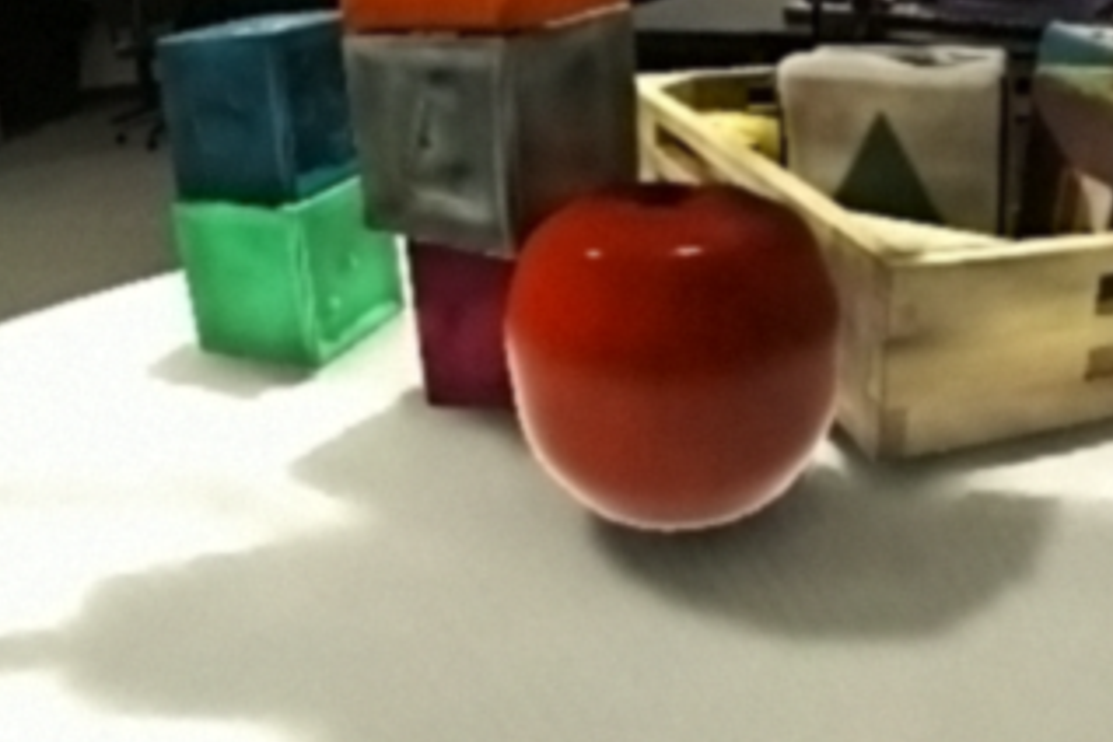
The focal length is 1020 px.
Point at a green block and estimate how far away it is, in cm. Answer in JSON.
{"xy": [246, 309], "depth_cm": 31.4}
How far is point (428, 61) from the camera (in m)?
0.233
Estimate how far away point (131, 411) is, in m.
0.289
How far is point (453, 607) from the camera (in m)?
0.206
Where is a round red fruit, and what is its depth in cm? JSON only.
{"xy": [617, 320], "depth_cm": 19.2}
